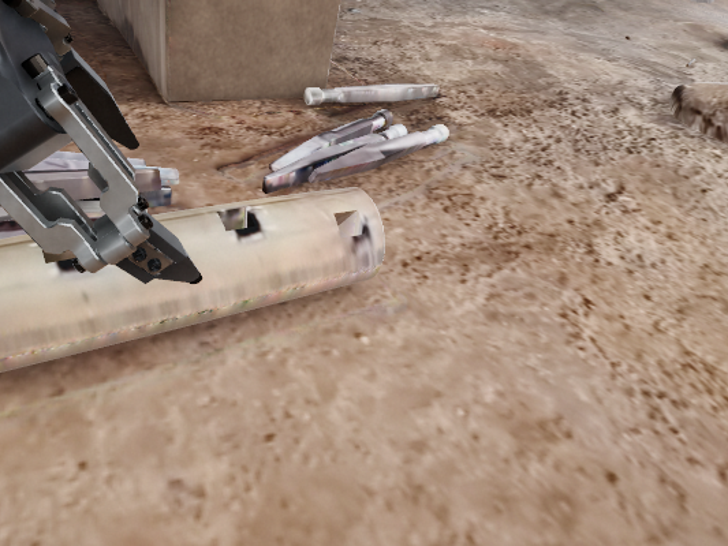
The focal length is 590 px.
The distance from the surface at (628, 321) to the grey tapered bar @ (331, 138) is 310 millimeters.
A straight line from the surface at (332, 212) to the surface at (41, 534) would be 226 millimeters long.
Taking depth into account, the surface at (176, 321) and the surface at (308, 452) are 101 millimeters apart.
